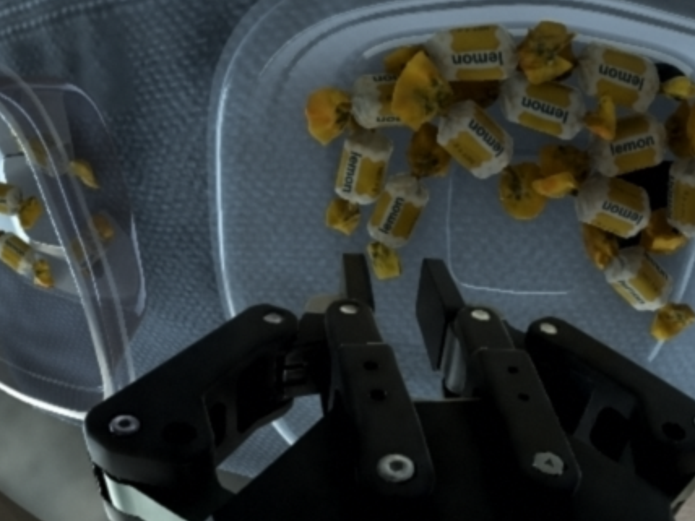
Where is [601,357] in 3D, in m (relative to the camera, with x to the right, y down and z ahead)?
(0.062, 0.024, 0.112)

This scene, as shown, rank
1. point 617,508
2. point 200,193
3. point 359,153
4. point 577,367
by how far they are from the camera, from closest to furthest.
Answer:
point 617,508 < point 577,367 < point 359,153 < point 200,193

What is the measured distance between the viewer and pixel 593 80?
12.5 cm

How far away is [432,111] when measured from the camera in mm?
139

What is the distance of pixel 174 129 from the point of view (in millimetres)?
182

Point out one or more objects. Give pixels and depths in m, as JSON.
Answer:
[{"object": "wrapped candies", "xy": [686, 203], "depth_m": 0.131}, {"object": "sweet", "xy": [371, 107], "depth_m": 0.140}]

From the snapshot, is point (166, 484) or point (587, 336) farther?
point (587, 336)

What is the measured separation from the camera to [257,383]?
0.122 metres

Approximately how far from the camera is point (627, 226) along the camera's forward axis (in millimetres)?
142

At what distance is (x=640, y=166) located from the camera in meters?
0.133

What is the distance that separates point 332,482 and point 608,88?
12.2 cm

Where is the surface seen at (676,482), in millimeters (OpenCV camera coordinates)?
(69, 46, 85)

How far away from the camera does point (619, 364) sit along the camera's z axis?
0.361ft

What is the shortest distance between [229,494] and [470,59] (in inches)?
4.72

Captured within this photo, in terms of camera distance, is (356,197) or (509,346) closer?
(509,346)

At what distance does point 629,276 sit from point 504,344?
64 millimetres

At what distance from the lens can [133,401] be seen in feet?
0.278

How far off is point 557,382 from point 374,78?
100mm
